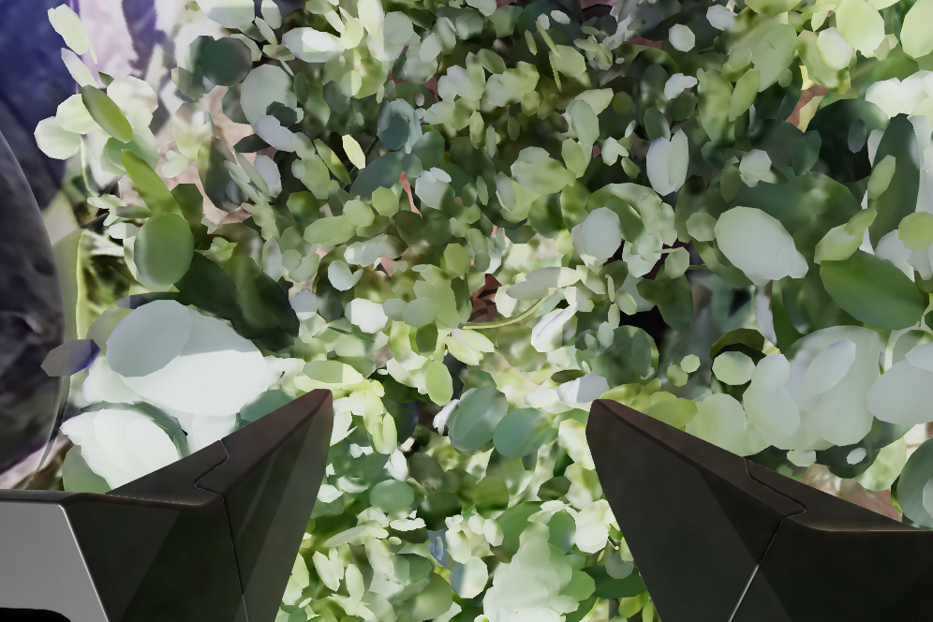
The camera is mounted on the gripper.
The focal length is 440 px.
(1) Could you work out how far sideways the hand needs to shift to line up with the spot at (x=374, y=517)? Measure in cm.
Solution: Left 2.4 cm
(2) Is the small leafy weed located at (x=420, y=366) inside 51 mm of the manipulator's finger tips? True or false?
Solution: True
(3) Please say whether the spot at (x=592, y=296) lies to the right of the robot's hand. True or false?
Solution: True
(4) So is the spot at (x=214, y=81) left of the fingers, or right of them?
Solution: Left
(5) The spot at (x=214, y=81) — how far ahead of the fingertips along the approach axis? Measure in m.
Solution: 0.077 m
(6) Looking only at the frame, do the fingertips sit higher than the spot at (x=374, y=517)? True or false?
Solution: True
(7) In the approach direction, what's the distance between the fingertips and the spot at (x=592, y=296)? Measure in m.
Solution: 0.027 m
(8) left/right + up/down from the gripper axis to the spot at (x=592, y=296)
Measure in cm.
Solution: Right 3.8 cm and up 2.3 cm
